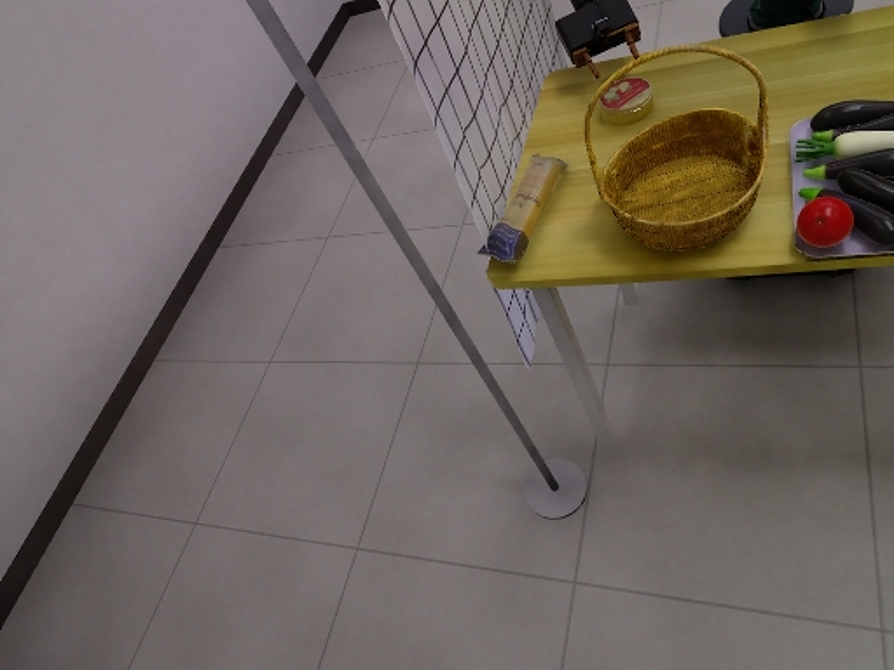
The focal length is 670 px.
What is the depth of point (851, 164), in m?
0.990
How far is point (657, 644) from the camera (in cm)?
141.5
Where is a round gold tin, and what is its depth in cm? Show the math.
Position in the image: (648, 109)
Edge pixels: (607, 122), (654, 105)
Span in the image = sqrt((654 - 607)^2 + (122 - 105)^2) = 50 px
Actual span: about 9.0 cm
Depth = focal length * actual span / span in the image = 670 * 9.0 / 50 = 120.6 cm
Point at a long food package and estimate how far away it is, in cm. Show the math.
Position in the image: (522, 222)
Edge pixels: (510, 202), (540, 217)
Span in the image = sqrt((540 - 510)^2 + (217 - 202)^2) = 34 px
Actual span: about 6.2 cm
Depth = focal length * actual span / span in the image = 670 * 6.2 / 34 = 122.2 cm
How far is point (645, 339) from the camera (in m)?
1.869
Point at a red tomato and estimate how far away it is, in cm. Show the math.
Position in the image: (825, 211)
Edge pixels: (825, 197), (825, 247)
Span in the image = 247 - 197 = 50 px
Actual span: about 6.8 cm
Depth = focal length * actual span / span in the image = 670 * 6.8 / 50 = 91.1 cm
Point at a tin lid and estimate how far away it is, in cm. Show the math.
Position in the image: (624, 95)
Edge pixels: (600, 108), (649, 83)
Span in the image = sqrt((649 - 600)^2 + (108 - 83)^2) = 55 px
Actual span: about 10.0 cm
Depth = focal length * actual span / span in the image = 670 * 10.0 / 55 = 121.8 cm
